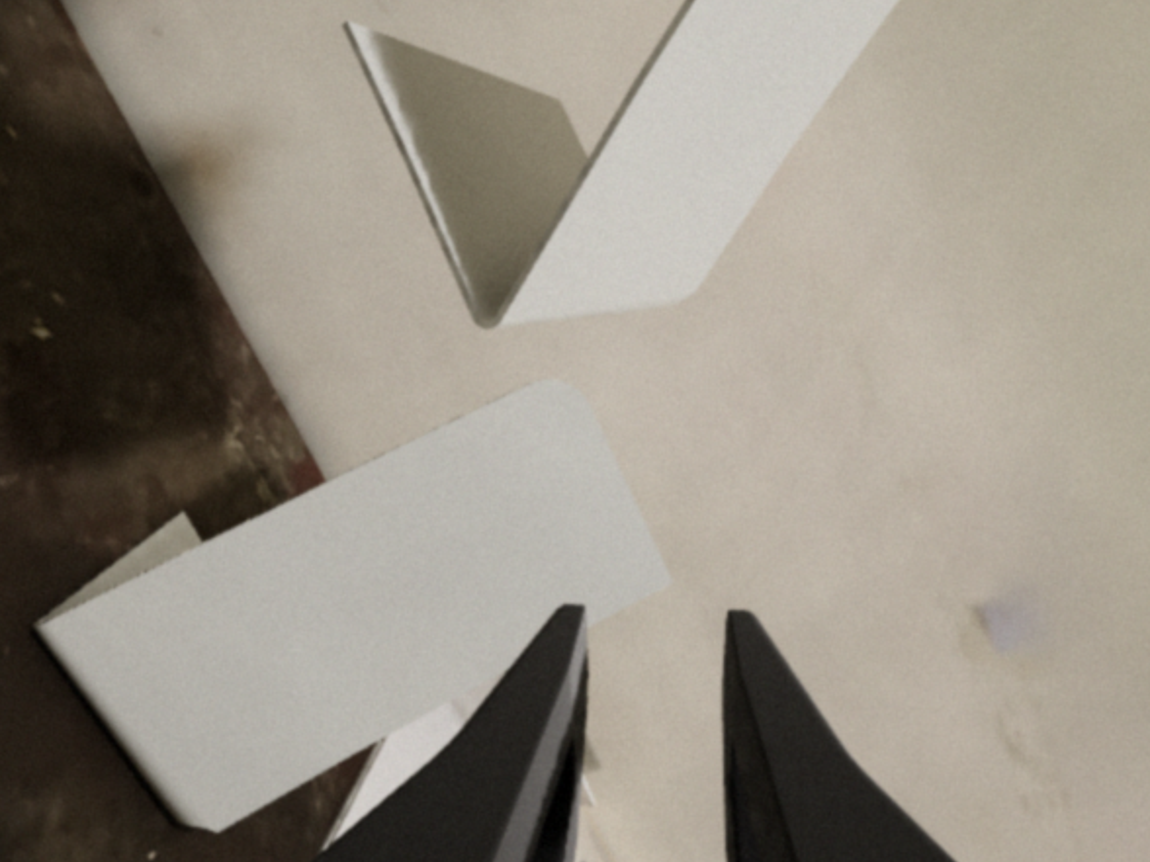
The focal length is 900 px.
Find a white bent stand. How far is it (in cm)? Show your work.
Location: (243, 626)
Edge pixels: (103, 724), (610, 447)
Size in the image = √((610 − 103)² + (724 − 447)²) = 578 px
True size ≈ 20.4 cm
Distance = focal length × true size / size in the image = 900 × 20.4 / 578 = 31.8 cm
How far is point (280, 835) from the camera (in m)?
0.39
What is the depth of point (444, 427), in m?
0.34
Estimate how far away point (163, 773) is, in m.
0.33
